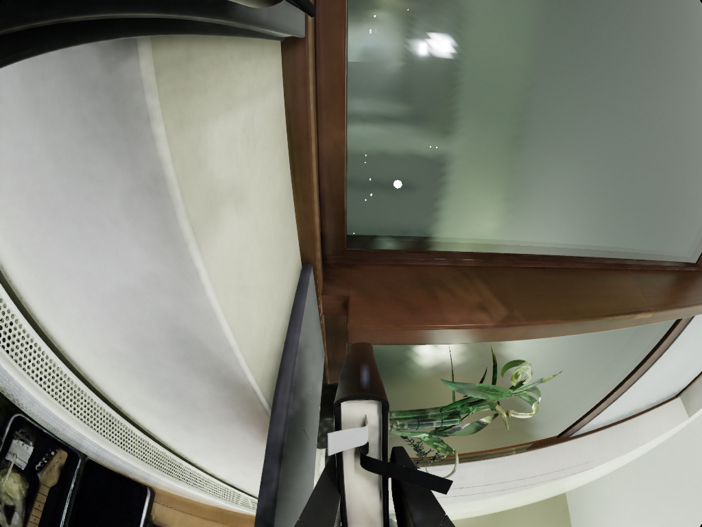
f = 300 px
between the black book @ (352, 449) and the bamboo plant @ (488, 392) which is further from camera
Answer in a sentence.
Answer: Of the pair the black book @ (352, 449) and the bamboo plant @ (488, 392), the one farther out is the bamboo plant.
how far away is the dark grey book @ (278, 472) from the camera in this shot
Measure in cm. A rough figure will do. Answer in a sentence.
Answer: The camera is separated from the dark grey book @ (278, 472) by 13 cm.
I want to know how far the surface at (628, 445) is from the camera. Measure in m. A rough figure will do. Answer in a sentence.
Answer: The camera sees the surface at (628, 445) at a depth of 0.64 m.
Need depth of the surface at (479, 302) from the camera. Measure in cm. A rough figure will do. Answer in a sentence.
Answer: In camera coordinates, the surface at (479, 302) has a depth of 29 cm.
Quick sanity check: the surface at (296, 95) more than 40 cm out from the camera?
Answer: No
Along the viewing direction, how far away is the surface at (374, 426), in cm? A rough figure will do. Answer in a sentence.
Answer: Looking through the camera, the surface at (374, 426) is about 8 cm away.
